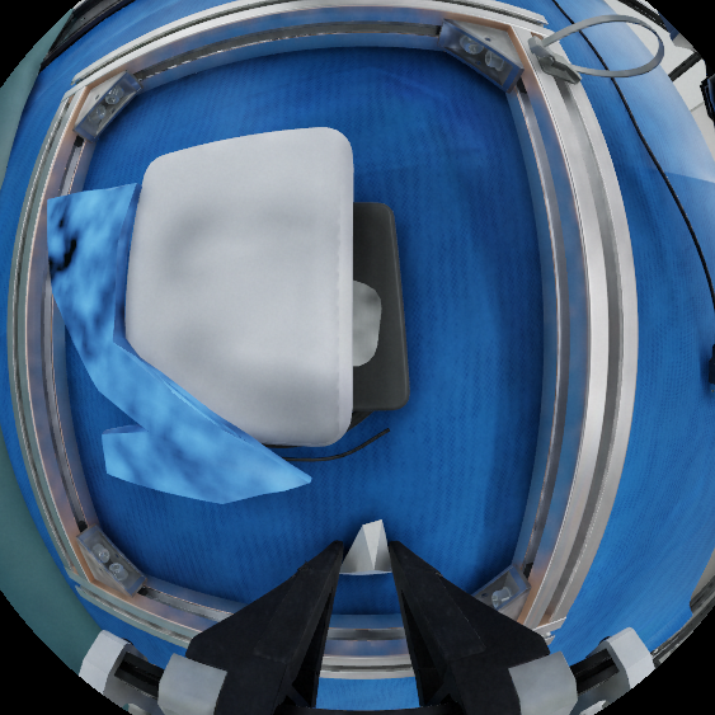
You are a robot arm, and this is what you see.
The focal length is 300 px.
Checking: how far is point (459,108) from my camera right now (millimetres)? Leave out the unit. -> 102
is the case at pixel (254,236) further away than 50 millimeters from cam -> yes
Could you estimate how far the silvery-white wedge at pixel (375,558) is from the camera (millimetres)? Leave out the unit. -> 101
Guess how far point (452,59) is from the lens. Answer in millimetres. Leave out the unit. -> 99
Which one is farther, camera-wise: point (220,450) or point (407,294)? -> point (407,294)
